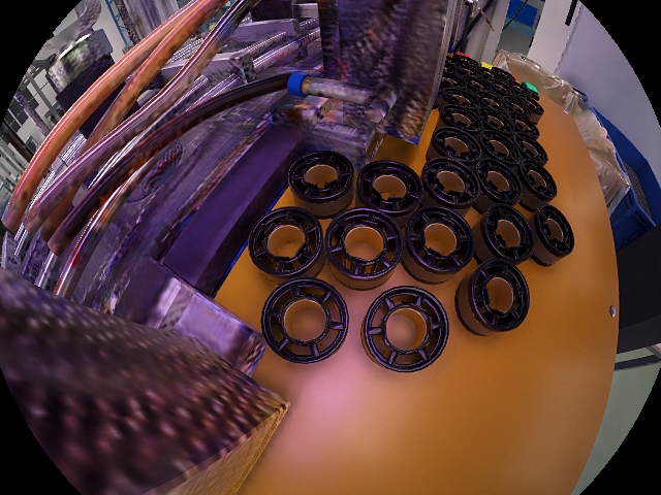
Estimate how far from the lens the spot at pixel column 530, row 192 is. Use m.
=> ~0.09 m.
I need to know if the spot at pixel column 224, row 106 is closer than 0.1 m to the camera. Yes or no?
=> Yes.
distance camera the spot at pixel column 355, row 65
Use m.
=> ~0.07 m.
Measured from the camera, is the bare stator at column 308, row 172 farther than the spot at pixel column 92, row 340? Yes or no?
=> Yes.
